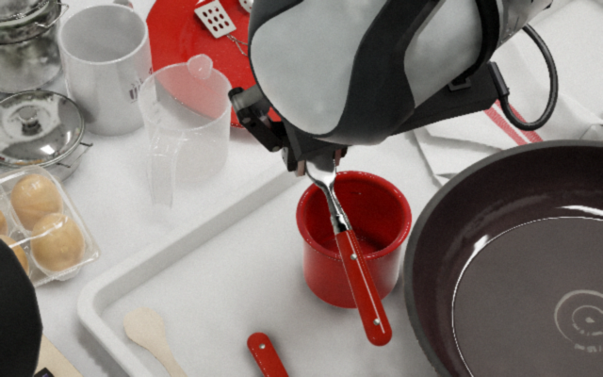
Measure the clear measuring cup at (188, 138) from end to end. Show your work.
Physical span ≈ 10.7 cm
Opposite edges: (180, 63), (194, 182)
Apparent span = √((194 − 180)² + (182 − 63)²) = 120 px
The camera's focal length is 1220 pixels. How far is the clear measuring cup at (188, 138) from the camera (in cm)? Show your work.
Distance = focal length × physical span ÷ apparent span = 1220 × 10.7 ÷ 120 = 108.8 cm
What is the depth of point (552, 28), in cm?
123.3
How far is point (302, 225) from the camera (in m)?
0.965
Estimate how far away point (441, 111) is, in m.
0.737
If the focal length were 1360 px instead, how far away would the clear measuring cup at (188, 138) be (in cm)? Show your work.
Distance = focal length × physical span ÷ apparent span = 1360 × 10.7 ÷ 120 = 121.3 cm
